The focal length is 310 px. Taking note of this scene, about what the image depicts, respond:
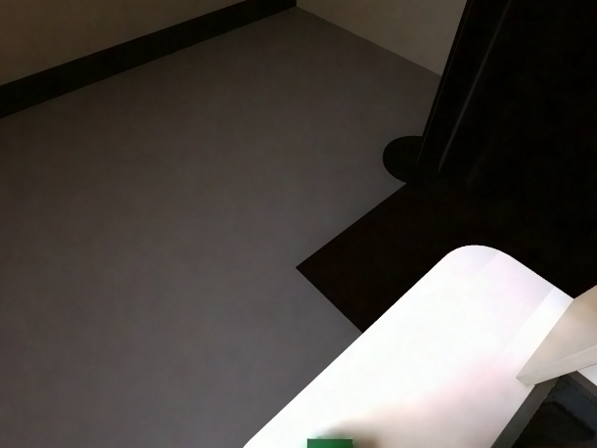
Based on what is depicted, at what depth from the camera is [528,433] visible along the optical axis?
0.175 metres

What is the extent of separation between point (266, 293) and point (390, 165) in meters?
0.656

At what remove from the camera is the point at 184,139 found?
1330mm

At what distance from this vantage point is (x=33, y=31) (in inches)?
56.09

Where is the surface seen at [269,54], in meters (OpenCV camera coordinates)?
(-0.123, -0.814, 1.737)

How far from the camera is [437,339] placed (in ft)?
0.731

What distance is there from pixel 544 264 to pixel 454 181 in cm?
39.4

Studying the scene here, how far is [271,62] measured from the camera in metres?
1.687

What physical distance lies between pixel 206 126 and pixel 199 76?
1.280ft

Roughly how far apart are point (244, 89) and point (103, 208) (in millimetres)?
811

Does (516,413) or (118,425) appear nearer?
(516,413)

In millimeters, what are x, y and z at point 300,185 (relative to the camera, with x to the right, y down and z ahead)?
(21, -116, 1134)

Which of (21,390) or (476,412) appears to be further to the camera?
(21,390)

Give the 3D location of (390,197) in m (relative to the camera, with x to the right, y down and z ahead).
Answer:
(0.323, -0.074, 1.068)

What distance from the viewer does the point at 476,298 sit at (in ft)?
0.797

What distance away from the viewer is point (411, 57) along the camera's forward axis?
1.632 metres

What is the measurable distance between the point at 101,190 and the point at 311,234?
76.4 cm

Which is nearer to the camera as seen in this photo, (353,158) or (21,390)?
(21,390)

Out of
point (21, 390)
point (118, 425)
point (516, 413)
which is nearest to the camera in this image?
point (516, 413)

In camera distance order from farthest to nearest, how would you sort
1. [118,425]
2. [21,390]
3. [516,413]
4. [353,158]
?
1. [353,158]
2. [21,390]
3. [118,425]
4. [516,413]

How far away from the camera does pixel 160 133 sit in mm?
1360

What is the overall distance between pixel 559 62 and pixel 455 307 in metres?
0.787

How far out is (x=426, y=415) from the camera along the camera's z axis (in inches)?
7.46
